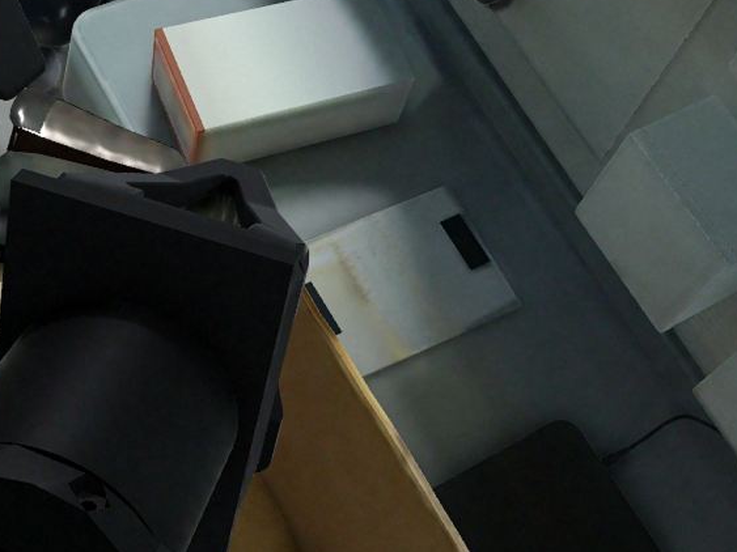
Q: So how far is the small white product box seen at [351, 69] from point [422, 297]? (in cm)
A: 15.2 cm
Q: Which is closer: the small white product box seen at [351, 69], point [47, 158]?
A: point [47, 158]
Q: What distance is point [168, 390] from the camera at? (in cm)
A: 26.9 cm
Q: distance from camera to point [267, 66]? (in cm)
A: 78.4 cm
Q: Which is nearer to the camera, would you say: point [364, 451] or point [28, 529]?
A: point [28, 529]
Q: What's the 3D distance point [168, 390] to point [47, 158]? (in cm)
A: 10.9 cm
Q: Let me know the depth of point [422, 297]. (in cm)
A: 78.9 cm
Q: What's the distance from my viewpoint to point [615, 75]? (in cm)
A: 73.8 cm
